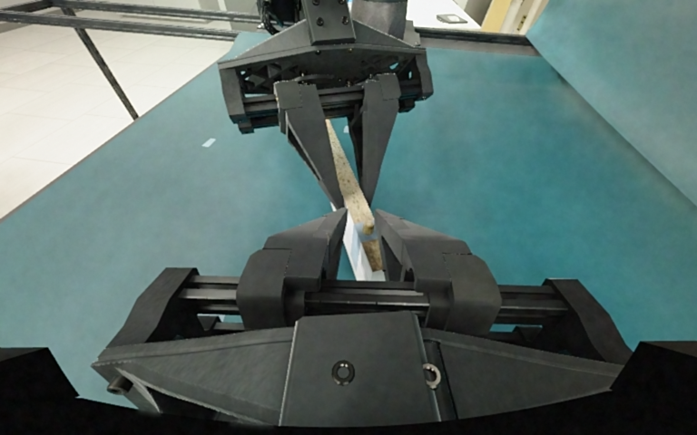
point column 525, row 167 observed depth	32.8 cm
point column 385, row 3 camera range	51.3 cm
measured distance point column 439, row 237 to point column 525, row 167	30.3 cm
viewer distance to point column 439, row 237	10.4 cm
point column 374, row 198/point column 290, row 152 closer to camera	point column 374, row 198
spatial distance point column 643, row 197 to point column 290, row 152	42.8 cm
direct distance point column 385, row 3–point column 374, row 198	47.5 cm
point column 643, row 197 camera range	29.8 cm
